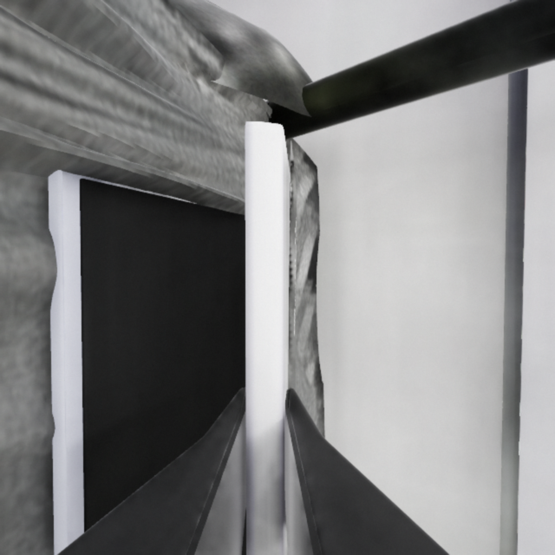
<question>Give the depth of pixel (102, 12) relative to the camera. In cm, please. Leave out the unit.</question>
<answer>10.4</answer>
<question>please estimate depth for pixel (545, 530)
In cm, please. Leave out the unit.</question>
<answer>20.5</answer>
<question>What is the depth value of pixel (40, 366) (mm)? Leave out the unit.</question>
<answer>103</answer>
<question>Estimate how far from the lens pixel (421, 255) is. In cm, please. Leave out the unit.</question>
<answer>23.3</answer>
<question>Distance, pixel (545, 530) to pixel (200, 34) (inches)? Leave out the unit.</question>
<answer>13.0</answer>
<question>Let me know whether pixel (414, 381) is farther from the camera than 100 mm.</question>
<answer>yes</answer>
